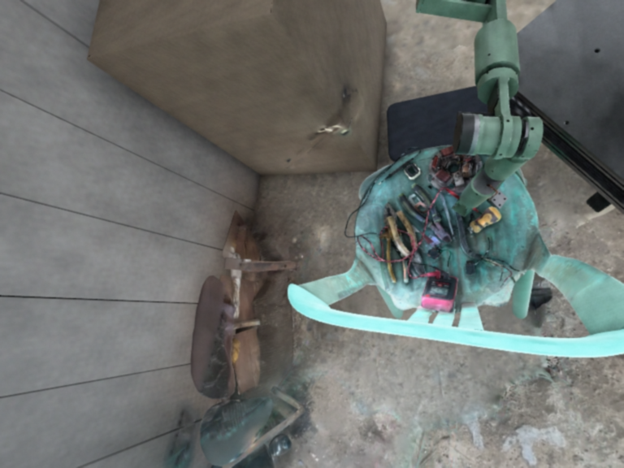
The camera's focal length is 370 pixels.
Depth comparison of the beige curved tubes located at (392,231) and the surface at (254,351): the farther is the surface at (254,351).
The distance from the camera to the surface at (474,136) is 502 mm.
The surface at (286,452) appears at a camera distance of 1356 mm.
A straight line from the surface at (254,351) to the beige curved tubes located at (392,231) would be 766 mm long.
